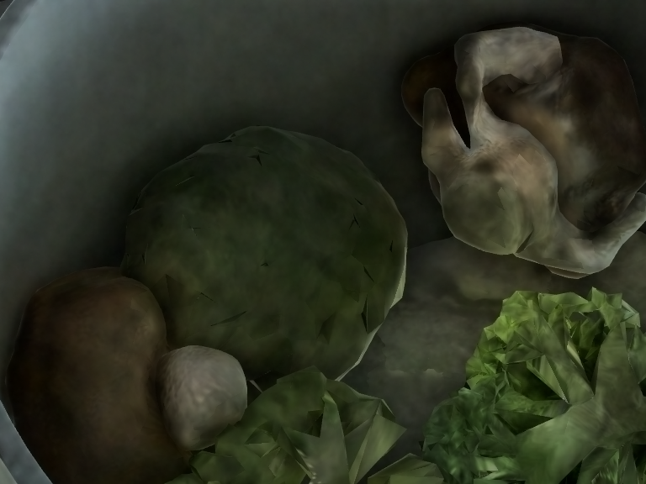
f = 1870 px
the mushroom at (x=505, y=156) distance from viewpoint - 375 millimeters
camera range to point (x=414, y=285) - 412 millimeters
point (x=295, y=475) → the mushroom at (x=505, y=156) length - 81 millimeters
